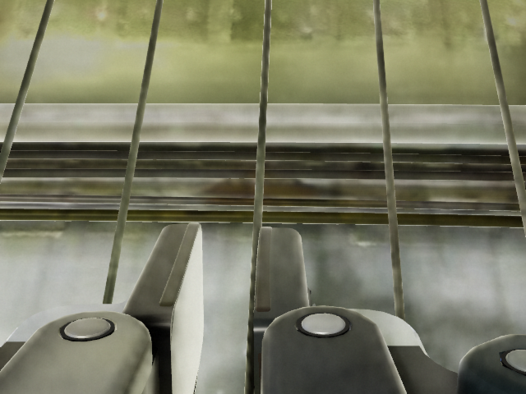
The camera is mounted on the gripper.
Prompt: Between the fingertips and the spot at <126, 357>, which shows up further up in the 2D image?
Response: the fingertips

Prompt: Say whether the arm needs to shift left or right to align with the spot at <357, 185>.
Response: right

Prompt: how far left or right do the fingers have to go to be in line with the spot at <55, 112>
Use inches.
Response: 1.9 inches to the left

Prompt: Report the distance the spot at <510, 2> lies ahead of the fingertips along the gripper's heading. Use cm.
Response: about 13.7 centimetres

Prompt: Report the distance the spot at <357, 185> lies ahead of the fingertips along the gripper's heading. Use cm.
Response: about 6.7 centimetres

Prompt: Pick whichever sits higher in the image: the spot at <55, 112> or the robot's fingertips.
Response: the spot at <55, 112>

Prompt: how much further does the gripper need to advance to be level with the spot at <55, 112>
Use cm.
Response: about 5.8 centimetres

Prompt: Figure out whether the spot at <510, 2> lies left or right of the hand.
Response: right

